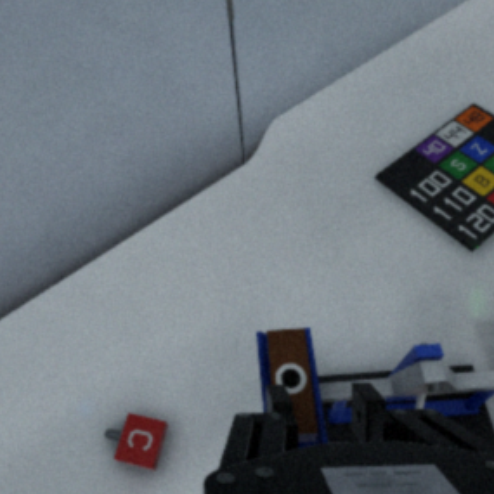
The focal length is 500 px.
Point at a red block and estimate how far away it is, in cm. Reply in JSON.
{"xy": [146, 441], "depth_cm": 29.1}
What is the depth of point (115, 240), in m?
0.423
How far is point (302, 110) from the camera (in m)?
0.449
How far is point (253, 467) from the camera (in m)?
0.131
